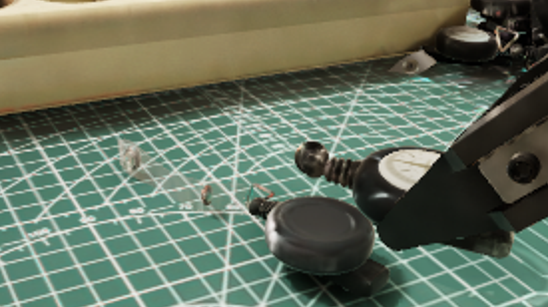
From where the picture was taken, the cream power strip at <72, 48> is about 30 cm away.
Of the two, the round black keychain at <375, 192> and pixel <439, 6>, the one nearest the camera is the round black keychain at <375, 192>.
Pixel <347, 260> is at a depth of 20 cm.
Of pixel <535, 20> and pixel <80, 304>, the camera is closer to pixel <80, 304>.
Going straight from the round black keychain at <375, 192> to the cream power strip at <72, 48> covers 18 cm.
As far as I can tell, pixel <46, 254> is 22 cm from the camera.
Between pixel <202, 170> and pixel <80, 304>, the distance is 9 cm.
Pixel <535, 20> and pixel <367, 290> sit about 23 cm from each other.
